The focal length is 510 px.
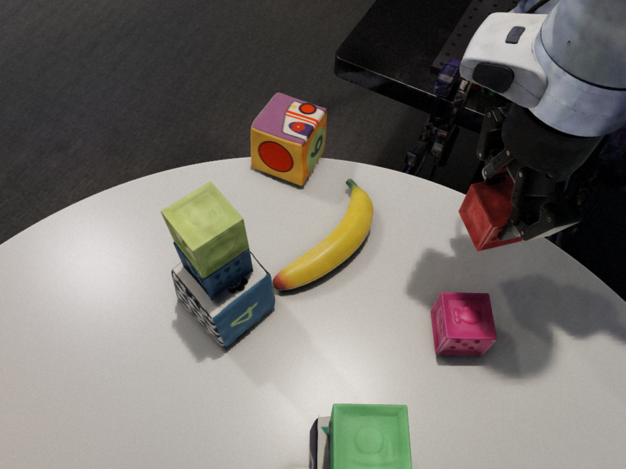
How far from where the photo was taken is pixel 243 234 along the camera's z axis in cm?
47.0

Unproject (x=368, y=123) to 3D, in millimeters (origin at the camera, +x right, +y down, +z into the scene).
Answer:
(194, -387, 1765)

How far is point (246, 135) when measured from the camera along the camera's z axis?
172.6 cm

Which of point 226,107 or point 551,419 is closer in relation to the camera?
point 551,419

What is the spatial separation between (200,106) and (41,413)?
1414 millimetres

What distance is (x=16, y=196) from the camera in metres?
1.581

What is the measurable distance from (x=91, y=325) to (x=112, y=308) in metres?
0.030

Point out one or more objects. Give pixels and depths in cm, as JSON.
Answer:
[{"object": "magenta block", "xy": [468, 336], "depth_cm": 53.3}, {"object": "lime green block", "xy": [195, 229], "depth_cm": 44.6}, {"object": "soft block", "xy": [240, 308], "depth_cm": 53.5}, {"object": "blue block", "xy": [239, 265], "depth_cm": 51.6}, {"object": "yellow banana", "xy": [308, 270], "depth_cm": 59.8}]

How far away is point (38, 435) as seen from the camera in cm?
52.6

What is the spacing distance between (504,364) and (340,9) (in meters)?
1.864

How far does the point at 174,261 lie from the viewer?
0.635 metres

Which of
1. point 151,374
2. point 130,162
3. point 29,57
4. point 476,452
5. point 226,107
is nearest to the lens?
point 476,452

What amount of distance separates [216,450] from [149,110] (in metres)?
1.497

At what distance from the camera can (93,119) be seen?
1.754m

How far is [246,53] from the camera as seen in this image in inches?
76.51

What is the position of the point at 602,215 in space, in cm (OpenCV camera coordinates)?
(89.7, -6.0, 157.8)

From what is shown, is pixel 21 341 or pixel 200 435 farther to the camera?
pixel 21 341

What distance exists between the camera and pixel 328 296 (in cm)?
61.3
